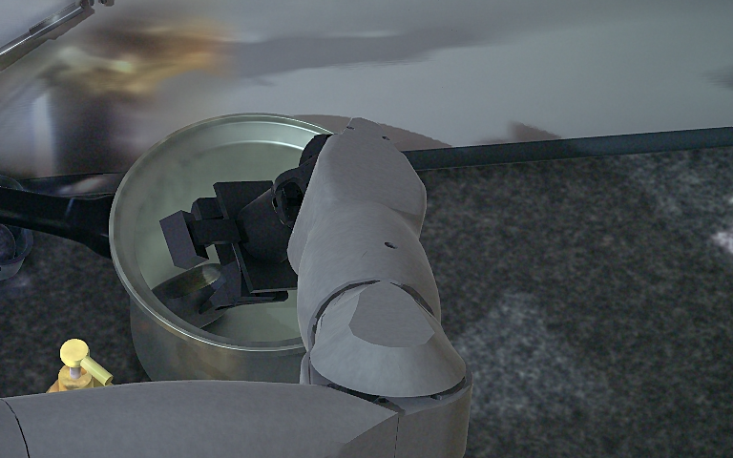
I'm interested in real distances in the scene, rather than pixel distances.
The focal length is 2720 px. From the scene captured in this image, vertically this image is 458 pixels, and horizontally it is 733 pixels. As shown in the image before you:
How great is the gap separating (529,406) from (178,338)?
33.4 cm

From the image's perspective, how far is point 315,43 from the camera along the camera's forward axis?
241.2cm

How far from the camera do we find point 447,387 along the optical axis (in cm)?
181.9

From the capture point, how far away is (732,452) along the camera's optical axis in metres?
2.392

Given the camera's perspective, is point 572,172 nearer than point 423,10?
No

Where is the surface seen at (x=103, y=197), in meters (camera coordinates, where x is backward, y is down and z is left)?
(-2.344, -0.027, 0.227)

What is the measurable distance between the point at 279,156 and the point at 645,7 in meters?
0.357

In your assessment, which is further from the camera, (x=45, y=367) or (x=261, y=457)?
(x=45, y=367)

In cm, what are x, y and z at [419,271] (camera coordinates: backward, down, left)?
(-198.4, 3.1, -3.9)

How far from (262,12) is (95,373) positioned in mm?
419

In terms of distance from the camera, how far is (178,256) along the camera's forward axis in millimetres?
2263

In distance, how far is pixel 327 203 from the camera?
209.5cm

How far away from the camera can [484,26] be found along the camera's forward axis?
2.427 meters

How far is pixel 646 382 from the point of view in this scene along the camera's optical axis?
2432 mm

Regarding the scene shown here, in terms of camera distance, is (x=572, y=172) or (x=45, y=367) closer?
(x=45, y=367)

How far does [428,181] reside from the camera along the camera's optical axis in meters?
2.554

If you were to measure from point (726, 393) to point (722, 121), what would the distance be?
0.976 feet
